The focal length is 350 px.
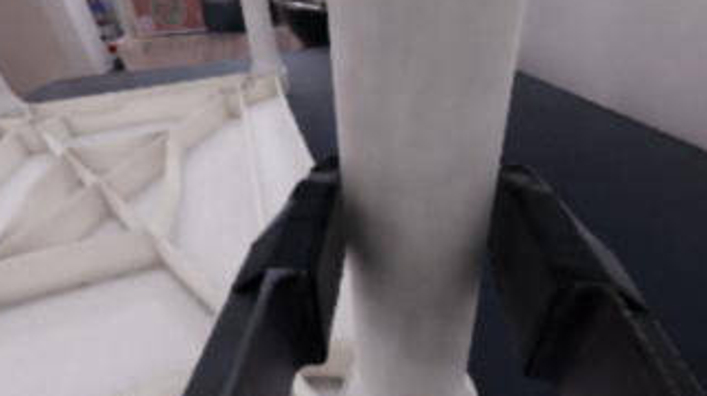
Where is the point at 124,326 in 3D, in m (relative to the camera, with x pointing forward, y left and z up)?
(0.243, 0.148, -0.081)

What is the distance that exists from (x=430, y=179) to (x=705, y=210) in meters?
0.367

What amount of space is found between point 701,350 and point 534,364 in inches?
8.63

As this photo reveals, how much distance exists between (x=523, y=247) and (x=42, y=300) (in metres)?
0.327

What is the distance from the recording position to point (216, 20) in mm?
1046

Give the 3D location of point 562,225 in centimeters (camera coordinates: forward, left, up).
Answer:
(6.5, -3.9, -0.4)

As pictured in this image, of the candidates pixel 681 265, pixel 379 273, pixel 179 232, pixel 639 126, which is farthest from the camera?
pixel 639 126

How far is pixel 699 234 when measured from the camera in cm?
27.2

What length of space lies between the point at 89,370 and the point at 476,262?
0.797 feet

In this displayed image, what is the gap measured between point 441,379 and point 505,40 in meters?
0.096

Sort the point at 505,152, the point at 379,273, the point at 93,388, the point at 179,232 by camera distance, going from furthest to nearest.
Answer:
the point at 505,152, the point at 179,232, the point at 93,388, the point at 379,273

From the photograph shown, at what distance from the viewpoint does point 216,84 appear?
554 millimetres

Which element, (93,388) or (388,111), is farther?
(93,388)

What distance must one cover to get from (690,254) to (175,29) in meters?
1.276

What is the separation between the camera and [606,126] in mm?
420

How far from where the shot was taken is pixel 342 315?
0.236 meters

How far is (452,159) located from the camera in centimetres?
6.3

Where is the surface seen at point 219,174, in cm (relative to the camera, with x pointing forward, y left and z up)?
(38.4, 14.4, 2.9)

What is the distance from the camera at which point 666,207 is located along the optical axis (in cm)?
29.8

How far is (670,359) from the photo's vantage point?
0.052 m

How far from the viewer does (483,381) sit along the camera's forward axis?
202 millimetres

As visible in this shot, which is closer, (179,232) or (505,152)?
(179,232)

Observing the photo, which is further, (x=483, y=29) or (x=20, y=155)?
(x=20, y=155)
